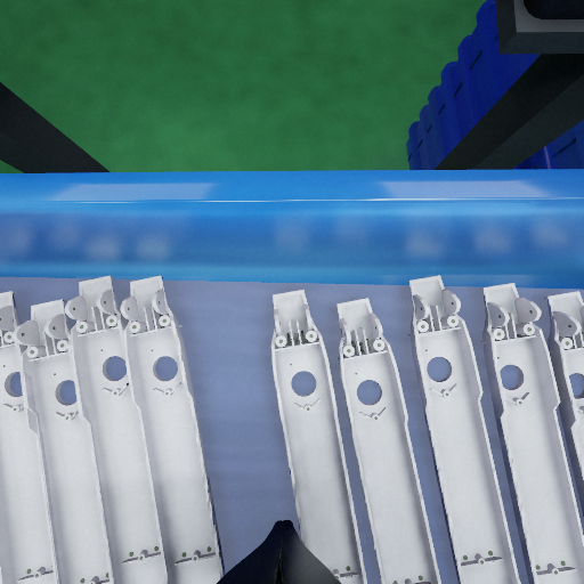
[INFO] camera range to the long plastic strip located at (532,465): 14.9 centimetres
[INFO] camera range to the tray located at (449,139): 67.8 centimetres
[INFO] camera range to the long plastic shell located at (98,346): 15.4 centimetres
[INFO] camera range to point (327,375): 14.2 centimetres
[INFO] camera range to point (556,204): 9.7 centimetres
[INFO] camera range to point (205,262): 15.2 centimetres
